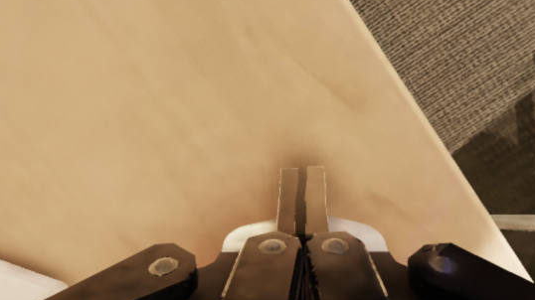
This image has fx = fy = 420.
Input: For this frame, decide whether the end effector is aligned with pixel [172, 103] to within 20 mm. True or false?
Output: False
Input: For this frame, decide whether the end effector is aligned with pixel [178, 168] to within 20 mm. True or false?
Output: False
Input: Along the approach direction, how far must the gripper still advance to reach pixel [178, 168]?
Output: 8 mm
